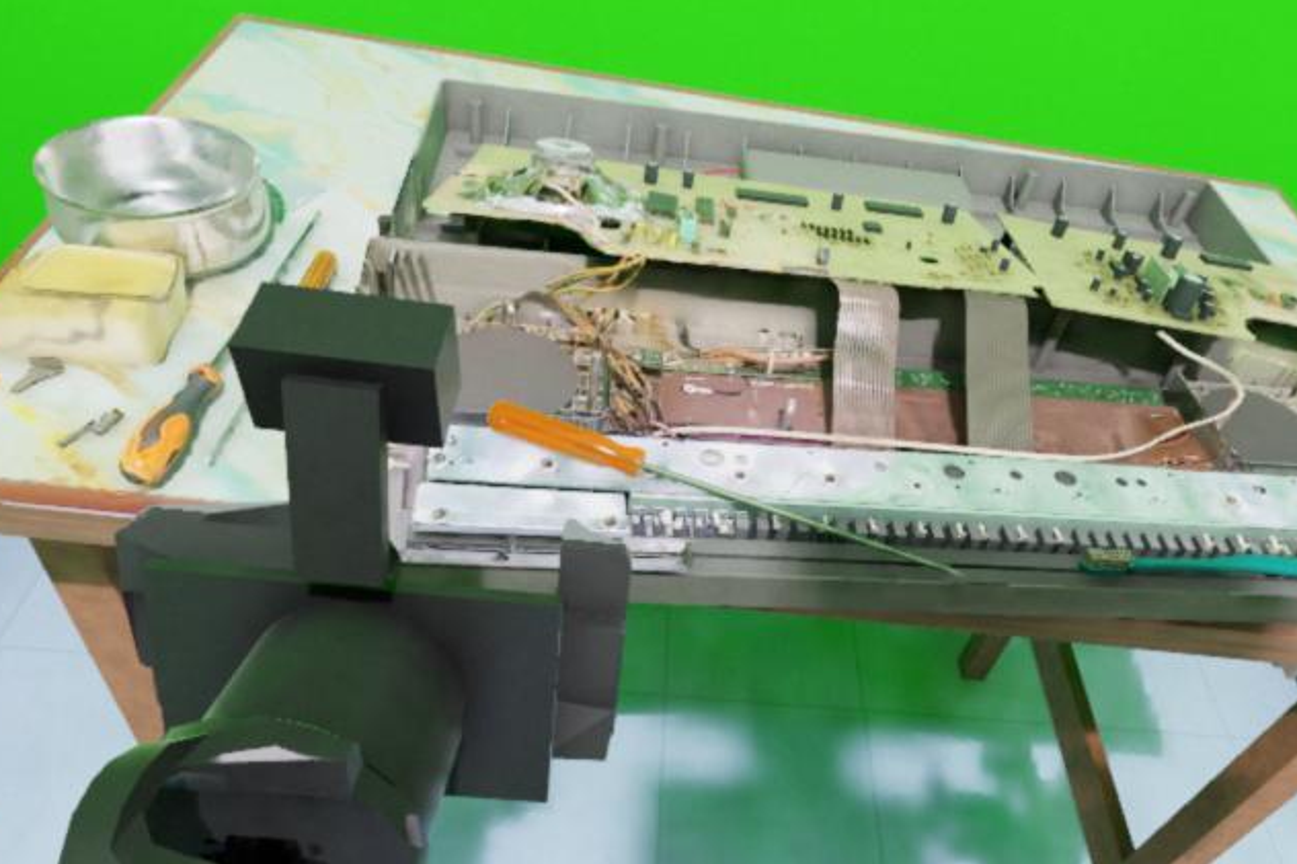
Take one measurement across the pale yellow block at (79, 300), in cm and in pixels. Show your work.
True size ≈ 6.9 cm
Endpoints: (77, 360), (82, 246)
Size in the image = sqrt((82 - 77)^2 + (360 - 246)^2) = 114 px
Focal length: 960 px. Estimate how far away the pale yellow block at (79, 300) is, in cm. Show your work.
Depth = focal length * true size / size in the image = 960 * 6.9 / 114 = 58.1 cm
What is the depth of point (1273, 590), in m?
0.573
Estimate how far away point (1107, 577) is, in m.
0.556
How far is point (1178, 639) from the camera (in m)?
0.563
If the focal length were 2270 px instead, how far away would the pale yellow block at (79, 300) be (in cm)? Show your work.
Depth = focal length * true size / size in the image = 2270 * 6.9 / 114 = 137.4 cm
